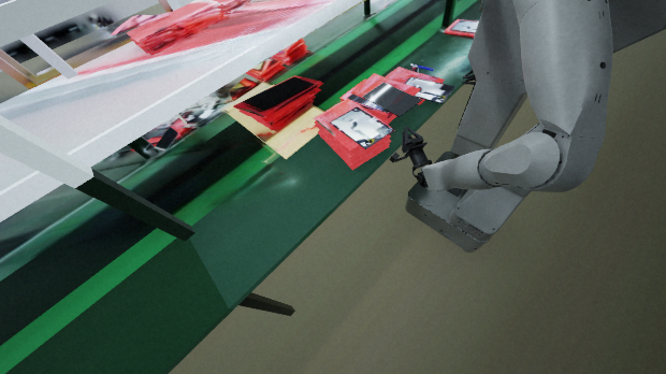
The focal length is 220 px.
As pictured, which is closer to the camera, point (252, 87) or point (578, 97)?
point (578, 97)

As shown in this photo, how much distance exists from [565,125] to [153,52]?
1327 mm

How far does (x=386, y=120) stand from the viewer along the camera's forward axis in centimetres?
106.3

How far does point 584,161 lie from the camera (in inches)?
14.67

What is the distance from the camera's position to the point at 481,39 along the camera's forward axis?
0.716 metres

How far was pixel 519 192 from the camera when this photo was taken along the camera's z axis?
1058mm

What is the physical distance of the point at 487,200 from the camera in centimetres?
113.2

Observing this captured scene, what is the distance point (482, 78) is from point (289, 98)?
0.845m

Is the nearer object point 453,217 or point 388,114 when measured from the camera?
point 388,114

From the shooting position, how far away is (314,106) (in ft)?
4.145

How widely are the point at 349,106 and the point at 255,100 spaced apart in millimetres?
525

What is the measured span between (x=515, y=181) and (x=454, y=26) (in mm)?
1558

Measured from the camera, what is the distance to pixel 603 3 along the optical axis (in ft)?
1.173

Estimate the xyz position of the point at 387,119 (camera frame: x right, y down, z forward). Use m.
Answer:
(0.258, -0.326, 1.047)

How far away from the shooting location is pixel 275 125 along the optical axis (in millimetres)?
1172

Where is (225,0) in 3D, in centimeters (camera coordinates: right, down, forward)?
(-51.7, -89.4, 102.7)

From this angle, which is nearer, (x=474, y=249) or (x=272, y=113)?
(x=272, y=113)
